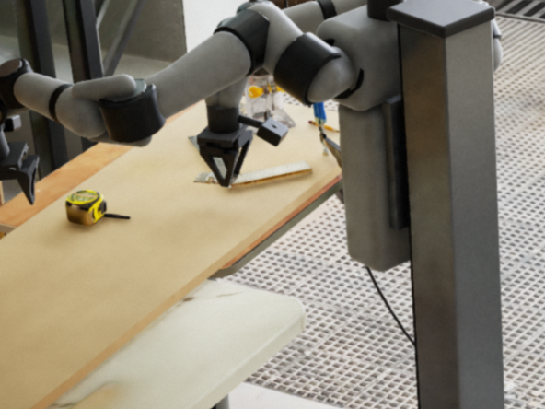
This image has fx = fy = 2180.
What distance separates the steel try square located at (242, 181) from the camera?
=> 12.5 feet
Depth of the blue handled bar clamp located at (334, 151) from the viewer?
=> 12.7 feet
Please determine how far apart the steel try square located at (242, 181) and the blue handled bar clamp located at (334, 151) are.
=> 0.6 feet
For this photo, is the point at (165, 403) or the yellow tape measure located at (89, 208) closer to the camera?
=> The point at (165, 403)
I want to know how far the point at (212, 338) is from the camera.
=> 11.1 feet
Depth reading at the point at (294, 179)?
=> 12.6 feet
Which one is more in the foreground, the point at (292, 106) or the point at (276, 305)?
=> The point at (276, 305)
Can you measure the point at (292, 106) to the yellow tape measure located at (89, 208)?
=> 1.9 feet
